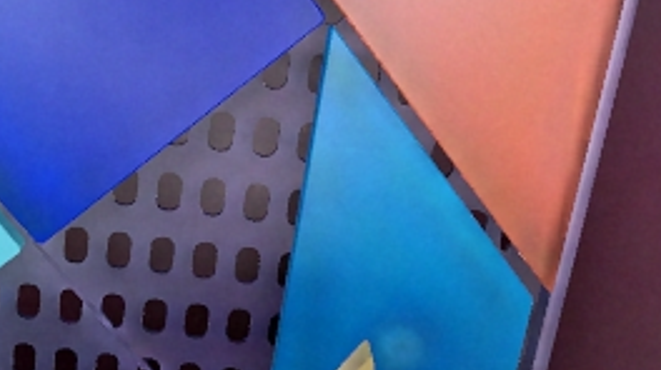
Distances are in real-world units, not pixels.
Q: Any idea how far the spot at (619, 1) is from the spot at (637, 176)? Use a full sentence.
A: A string stretched from the spot at (619, 1) to the spot at (637, 176) would measure 26 millimeters.
Q: How far does the spot at (221, 258) lie from the point of view of this shot? Use a full sentence.
A: The distance from the camera to the spot at (221, 258) is 134 millimeters.
Q: I'd like the distance from the camera to the spot at (339, 203). Use a full sentence.
A: The camera sees the spot at (339, 203) at a depth of 130 millimeters.
Q: how far is the spot at (304, 28) from the spot at (324, 318) in real life
Use a full sentence.
A: The estimated distance from the spot at (304, 28) to the spot at (324, 318) is 40 millimeters.
Q: The spot at (116, 188) to the spot at (339, 203), how far? Use a full sentence.
A: The spot at (116, 188) and the spot at (339, 203) are 31 millimeters apart.
Q: Tell me the distance between the camera and the spot at (324, 318). Use a full sentence.
A: From the viewpoint of this photo, the spot at (324, 318) is 134 millimeters away.
Q: Guess how far the spot at (637, 176) is from the lens. Use a full sentence.
A: The spot at (637, 176) sits 139 millimeters from the camera.
